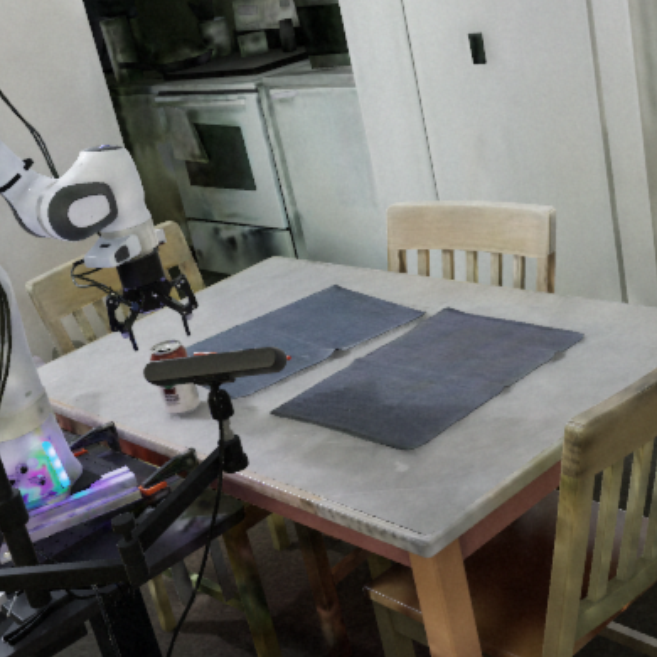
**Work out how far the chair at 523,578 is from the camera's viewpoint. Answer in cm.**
182 cm

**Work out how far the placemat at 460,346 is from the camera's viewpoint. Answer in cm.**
198 cm

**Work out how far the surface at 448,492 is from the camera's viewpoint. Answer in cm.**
153 cm

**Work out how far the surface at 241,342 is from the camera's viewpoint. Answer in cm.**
223 cm

